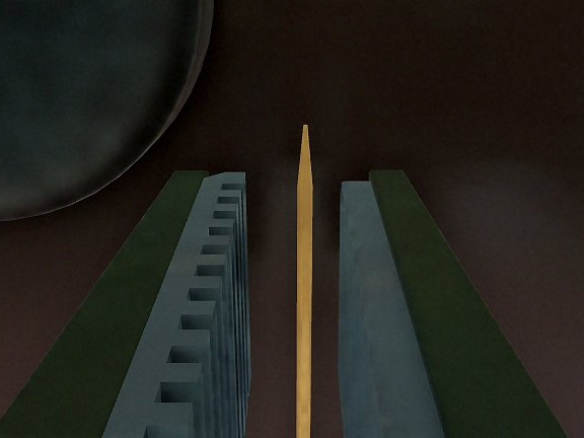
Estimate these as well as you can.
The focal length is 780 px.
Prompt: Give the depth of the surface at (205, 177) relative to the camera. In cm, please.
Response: 7.8

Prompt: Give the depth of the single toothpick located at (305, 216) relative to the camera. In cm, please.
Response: 10.0

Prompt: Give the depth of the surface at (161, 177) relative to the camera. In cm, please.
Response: 10.1

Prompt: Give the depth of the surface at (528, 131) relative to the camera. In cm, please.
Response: 9.9

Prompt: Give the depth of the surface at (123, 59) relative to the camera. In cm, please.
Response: 8.3

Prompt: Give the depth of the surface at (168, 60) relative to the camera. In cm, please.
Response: 8.3

